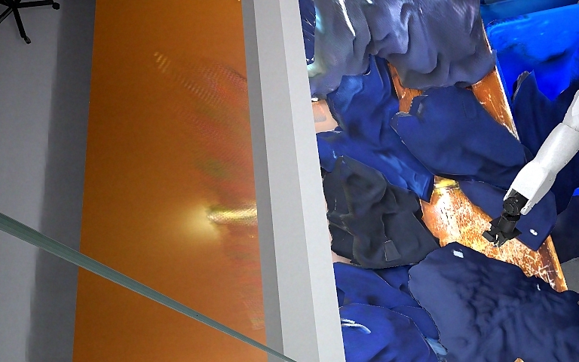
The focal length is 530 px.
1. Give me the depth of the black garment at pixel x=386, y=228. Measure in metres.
2.21 m
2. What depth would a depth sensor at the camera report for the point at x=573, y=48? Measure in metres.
2.88 m
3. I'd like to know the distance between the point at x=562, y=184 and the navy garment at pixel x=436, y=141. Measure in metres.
0.56 m
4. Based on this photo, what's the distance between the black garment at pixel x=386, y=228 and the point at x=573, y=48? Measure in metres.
1.61 m
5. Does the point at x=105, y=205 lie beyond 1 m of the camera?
Yes
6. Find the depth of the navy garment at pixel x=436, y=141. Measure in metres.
2.31 m
